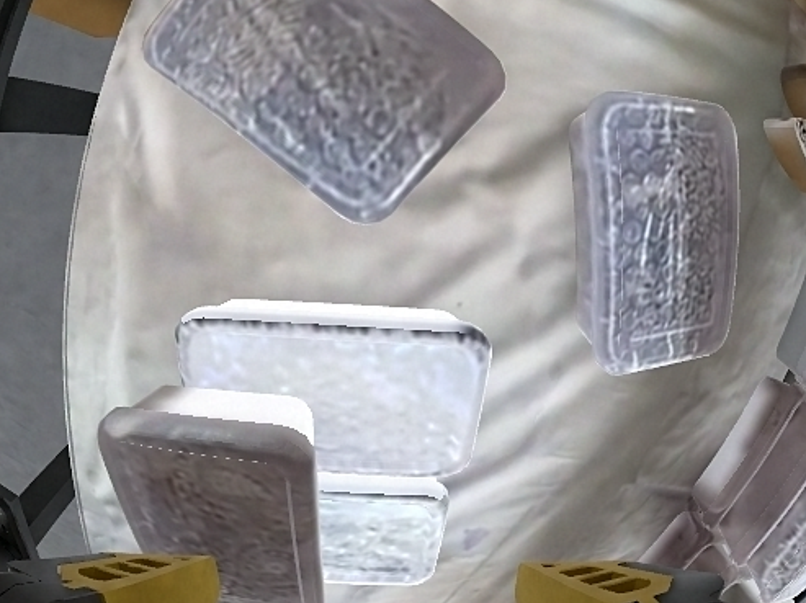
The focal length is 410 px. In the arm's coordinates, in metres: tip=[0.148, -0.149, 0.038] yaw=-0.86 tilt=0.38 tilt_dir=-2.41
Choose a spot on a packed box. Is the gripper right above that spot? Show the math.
Packed box: at (671, 285)
Going straight down, the gripper lands at: (369, 442)
Offset right in the picture ≈ 0.144 m
Offset up in the picture ≈ 0.079 m
Picture right, in the arm's axes = (cos(yaw), sin(yaw)) = (cos(-0.86), sin(-0.86)) = (0.652, -0.758)
Picture up, in the arm's axes = (-sin(yaw), cos(yaw)) = (0.758, 0.652)
Move = offset right * picture right + offset up * picture up = 0.144 * (0.652, -0.758) + 0.079 * (0.758, 0.652) = (0.154, -0.058) m
Target = tip + move = (0.148, -0.149) + (0.154, -0.058) = (0.302, -0.207) m
Length of the move = sqrt(0.154^2 + (-0.058)^2) = 0.165 m
Lined up (within 0.02 m)? 0.165 >= 0.02, so no
